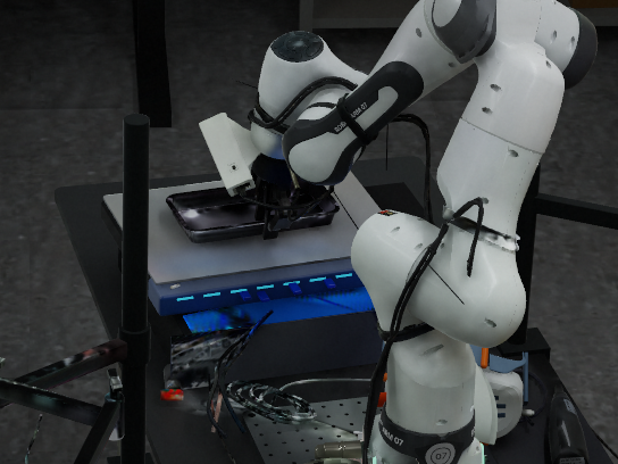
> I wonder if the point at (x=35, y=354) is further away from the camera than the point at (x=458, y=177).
Yes
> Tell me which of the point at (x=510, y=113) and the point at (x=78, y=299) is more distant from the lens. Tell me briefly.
Probably the point at (x=78, y=299).
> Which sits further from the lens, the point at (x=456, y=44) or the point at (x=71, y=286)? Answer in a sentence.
It would be the point at (x=71, y=286).
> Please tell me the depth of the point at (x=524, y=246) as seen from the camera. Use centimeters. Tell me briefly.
415 centimetres, roughly.
